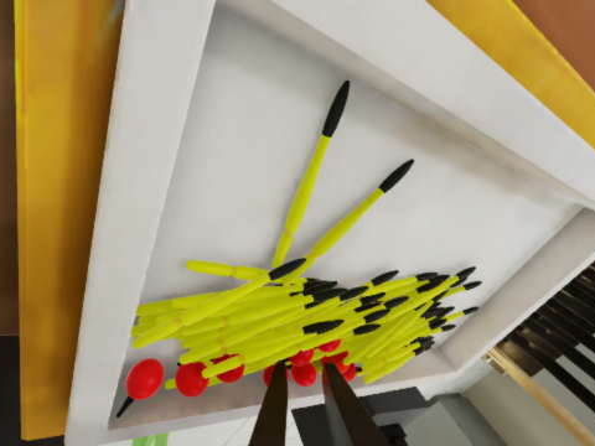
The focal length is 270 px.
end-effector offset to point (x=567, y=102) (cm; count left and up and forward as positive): [-8.3, +10.4, +2.1]
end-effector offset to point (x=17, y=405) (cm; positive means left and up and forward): [+17.2, -7.1, +2.6]
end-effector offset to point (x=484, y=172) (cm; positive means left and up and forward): [-6.8, +7.9, +2.6]
